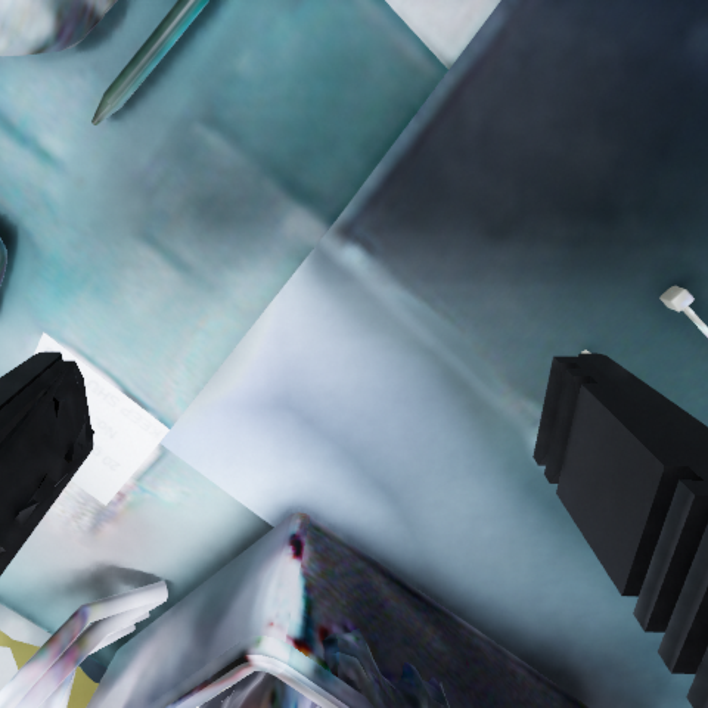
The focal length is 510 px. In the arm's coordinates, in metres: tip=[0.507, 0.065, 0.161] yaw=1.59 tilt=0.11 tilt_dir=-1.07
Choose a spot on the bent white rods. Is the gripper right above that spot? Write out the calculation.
Bent white rods: pixel (52, 673)
Going straight down, the gripper lands at: (347, 257)
Error right in the picture ≈ -0.099 m
Error up in the picture ≈ -0.142 m
Picture right, in the arm's axes = (cos(yaw), sin(yaw)) = (cos(1.59), sin(1.59)) = (-0.019, 1.000)
Picture up, in the arm's axes = (-sin(yaw), cos(yaw)) = (-1.000, -0.019)
Move = error right · picture right + error up · picture up = -0.099 · (-0.019, 1.000) + (-0.142) · (-1.000, -0.019) = (0.144, -0.096) m
Goal = tip + move = (0.507, 0.065) + (0.144, -0.096) = (0.651, -0.031) m
Distance to move = √(0.144² + (-0.096)²) = 0.173 m
Lined up (within 0.02 m)? 0.173 ≥ 0.02, so no
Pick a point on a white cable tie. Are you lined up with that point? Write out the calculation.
White cable tie: pixel (670, 300)
Going straight down, the gripper lands at: (347, 257)
Error right in the picture ≈ 0.082 m
Error up in the picture ≈ -0.008 m
Picture right, in the arm's axes = (cos(yaw), sin(yaw)) = (cos(1.59), sin(1.59)) = (-0.019, 1.000)
Picture up, in the arm's axes = (-sin(yaw), cos(yaw)) = (-1.000, -0.019)
Move = error right · picture right + error up · picture up = 0.082 · (-0.019, 1.000) + (-0.008) · (-1.000, -0.019) = (0.006, 0.082) m
Goal = tip + move = (0.507, 0.065) + (0.006, 0.082) = (0.513, 0.147) m
Distance to move = √(0.006² + 0.082²) = 0.082 m
Lined up (within 0.02 m)? 0.082 ≥ 0.02, so no
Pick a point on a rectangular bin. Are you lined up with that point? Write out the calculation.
Rectangular bin: pixel (260, 586)
Going straight down, the gripper lands at: (347, 257)
Error right in the picture ≈ -0.023 m
Error up in the picture ≈ -0.095 m
Picture right, in the arm's axes = (cos(yaw), sin(yaw)) = (cos(1.59), sin(1.59)) = (-0.019, 1.000)
Picture up, in the arm's axes = (-sin(yaw), cos(yaw)) = (-1.000, -0.019)
Move = error right · picture right + error up · picture up = -0.023 · (-0.019, 1.000) + (-0.095) · (-1.000, -0.019) = (0.095, -0.021) m
Goal = tip + move = (0.507, 0.065) + (0.095, -0.021) = (0.602, 0.044) m
Distance to move = √(0.095² + (-0.021)²) = 0.097 m
Lined up (within 0.02 m)? 0.097 ≥ 0.02, so no
